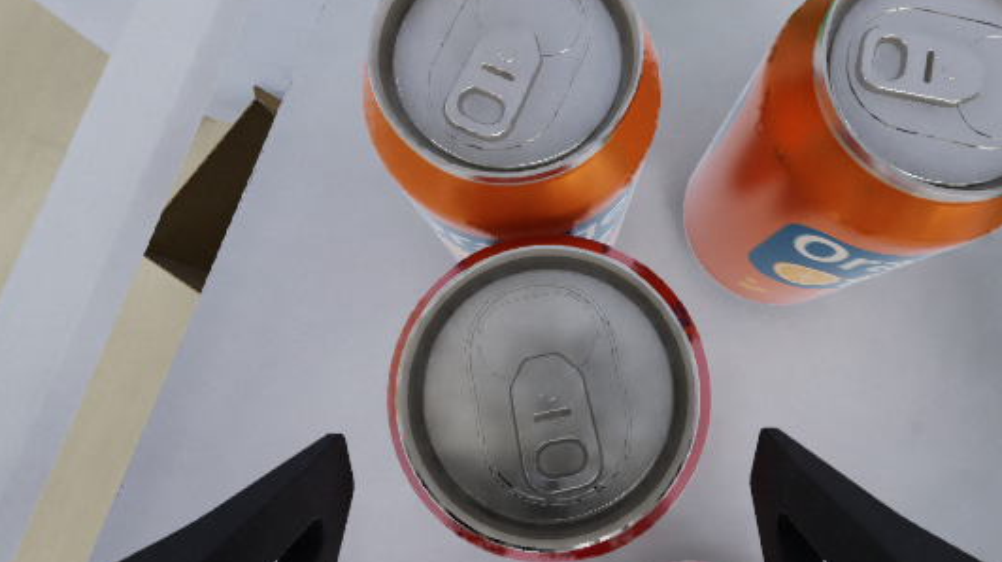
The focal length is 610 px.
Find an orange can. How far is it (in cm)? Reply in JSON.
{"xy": [514, 76], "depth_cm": 12.2}
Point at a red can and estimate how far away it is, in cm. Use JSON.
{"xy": [578, 353], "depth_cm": 11.4}
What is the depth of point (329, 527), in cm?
10.5
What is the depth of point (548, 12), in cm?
12.5
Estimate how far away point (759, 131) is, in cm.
13.8
